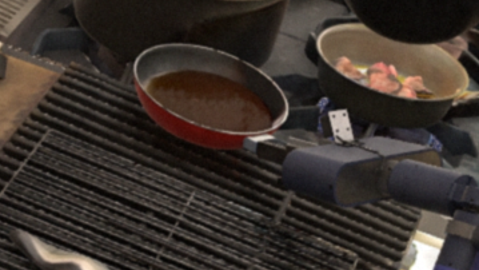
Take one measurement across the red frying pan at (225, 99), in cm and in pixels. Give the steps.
Actual size ≈ 18.8 cm
Opposite edges: (135, 85), (288, 110)
Size in the image = √((288 - 135)² + (110 - 85)²) = 155 px
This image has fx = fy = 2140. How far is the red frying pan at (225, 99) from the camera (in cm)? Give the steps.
Depth = focal length × actual size / size in the image = 2140 × 18.8 / 155 = 259.6 cm
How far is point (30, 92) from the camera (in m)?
2.546
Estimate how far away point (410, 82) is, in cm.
272.9
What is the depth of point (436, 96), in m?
2.731
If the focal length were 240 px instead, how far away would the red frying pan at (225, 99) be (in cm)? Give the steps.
Depth = focal length × actual size / size in the image = 240 × 18.8 / 155 = 29.1 cm
